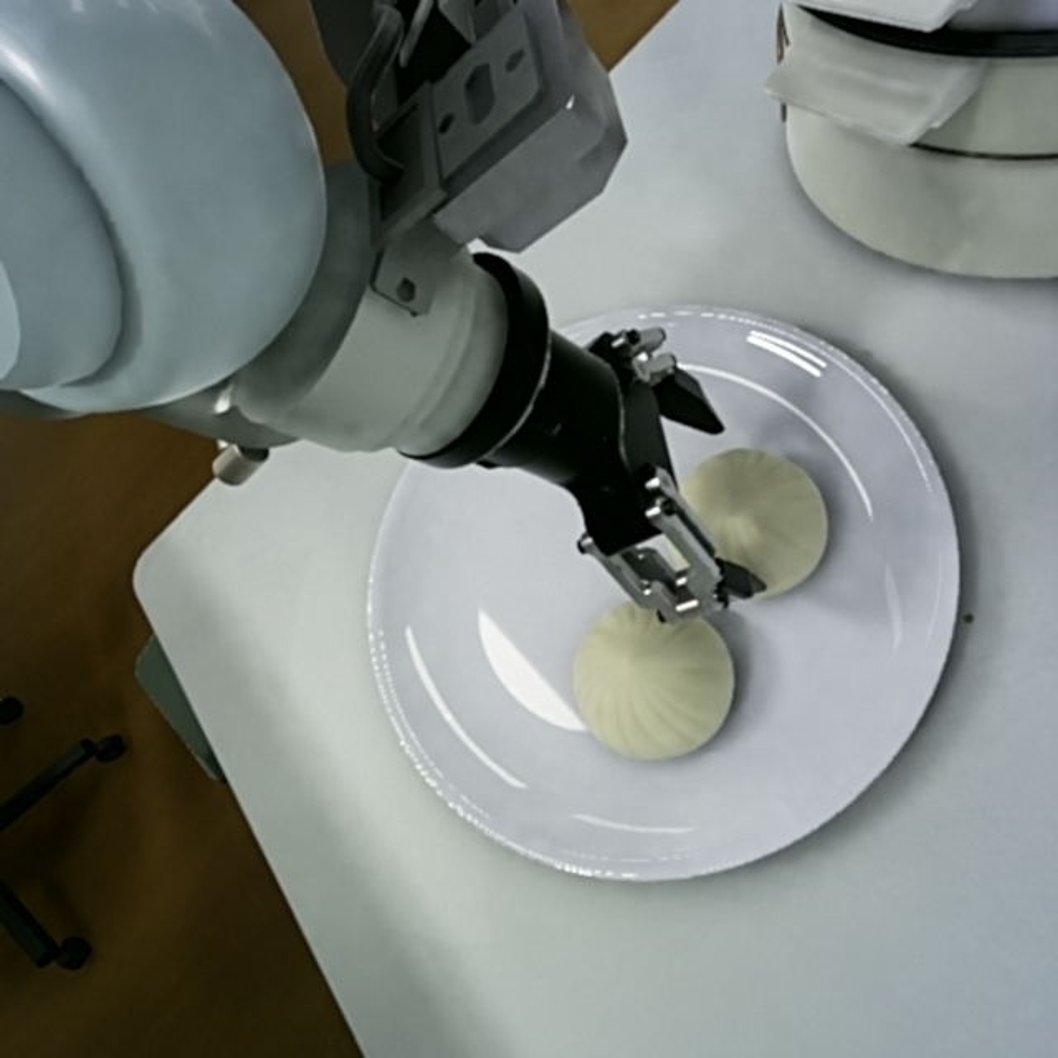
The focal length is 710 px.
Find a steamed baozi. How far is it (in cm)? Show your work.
Position in the image: (647, 708)
Edges: (573, 664), (730, 702)
Size in the image = sqrt((730 - 573)^2 + (702 - 664)^2) = 162 px
True size ≈ 7.6 cm
Distance = focal length * true size / size in the image = 710 * 7.6 / 162 = 33.3 cm
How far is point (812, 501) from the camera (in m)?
0.340
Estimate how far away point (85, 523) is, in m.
1.805
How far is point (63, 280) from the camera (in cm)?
12.4
